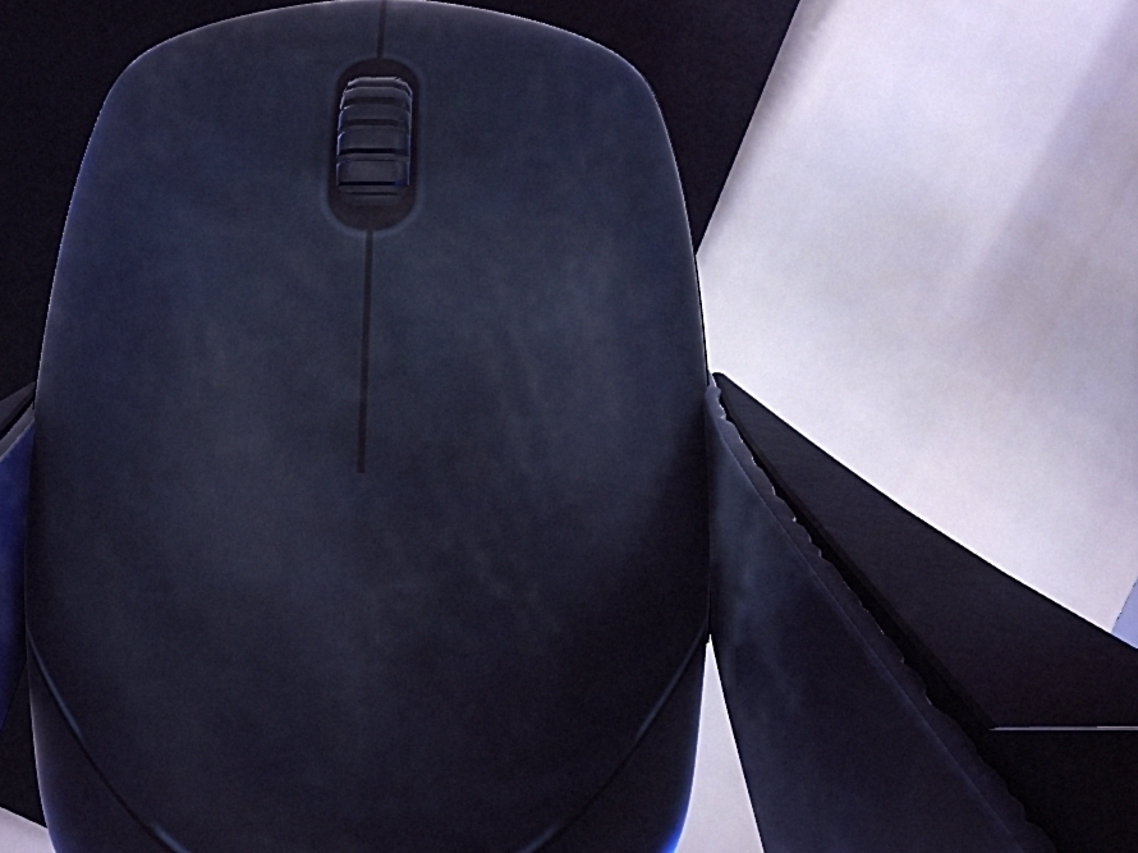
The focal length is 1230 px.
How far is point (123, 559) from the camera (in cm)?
9.9
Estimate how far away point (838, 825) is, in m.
0.081
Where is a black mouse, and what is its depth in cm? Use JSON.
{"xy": [407, 629], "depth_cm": 9.4}
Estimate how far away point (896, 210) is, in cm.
22.5
